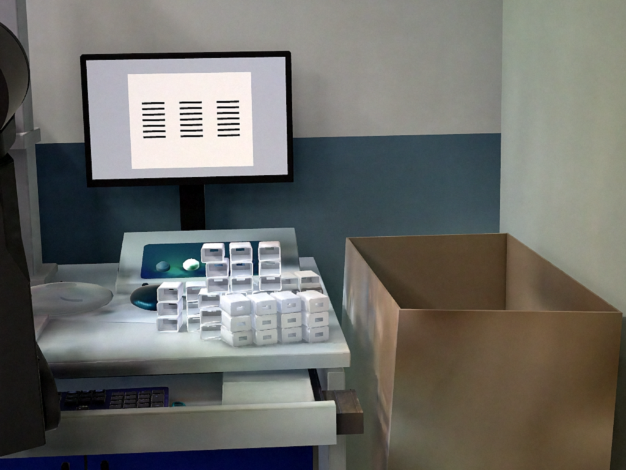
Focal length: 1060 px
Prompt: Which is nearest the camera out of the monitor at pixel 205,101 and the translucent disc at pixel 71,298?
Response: the translucent disc

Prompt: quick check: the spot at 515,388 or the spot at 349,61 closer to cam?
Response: the spot at 515,388

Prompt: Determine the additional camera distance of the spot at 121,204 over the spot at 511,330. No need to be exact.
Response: 0.8 m

